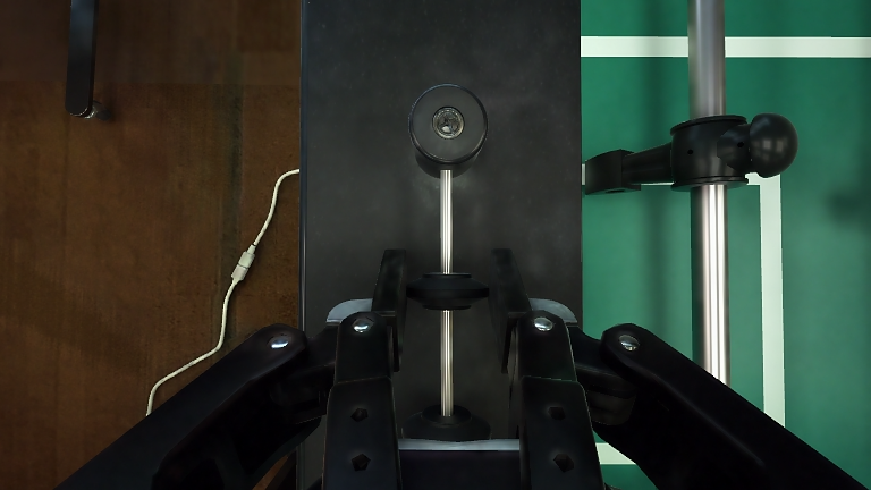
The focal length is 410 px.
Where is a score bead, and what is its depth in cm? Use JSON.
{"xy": [456, 297], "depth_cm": 13.4}
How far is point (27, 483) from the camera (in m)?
1.00
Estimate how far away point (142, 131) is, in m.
1.03
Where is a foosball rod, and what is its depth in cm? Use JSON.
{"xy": [705, 161], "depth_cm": 19.7}
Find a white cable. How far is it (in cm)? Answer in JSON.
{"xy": [250, 256], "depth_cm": 99.9}
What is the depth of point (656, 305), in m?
0.28
